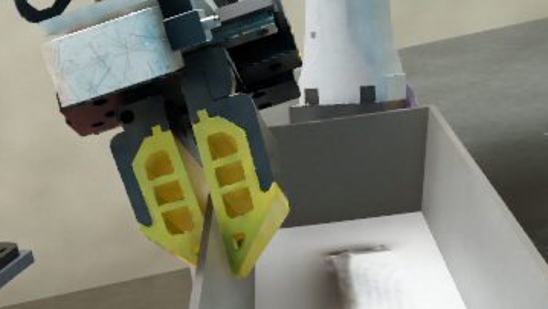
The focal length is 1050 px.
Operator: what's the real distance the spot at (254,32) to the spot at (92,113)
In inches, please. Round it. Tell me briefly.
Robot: About 3 inches apart.
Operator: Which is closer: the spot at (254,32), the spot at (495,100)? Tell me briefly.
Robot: The spot at (254,32), I think.
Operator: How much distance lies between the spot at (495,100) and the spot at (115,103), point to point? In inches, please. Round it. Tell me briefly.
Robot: Estimated: 33 inches.
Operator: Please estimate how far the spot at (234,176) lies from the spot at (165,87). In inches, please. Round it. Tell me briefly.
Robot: My estimate is 2 inches.
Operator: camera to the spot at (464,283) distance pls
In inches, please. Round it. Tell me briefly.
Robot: 17 inches or so.
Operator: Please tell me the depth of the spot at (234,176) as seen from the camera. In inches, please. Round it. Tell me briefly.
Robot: It's 17 inches away.
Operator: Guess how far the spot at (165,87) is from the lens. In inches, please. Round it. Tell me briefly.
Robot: The camera is 16 inches from the spot at (165,87).
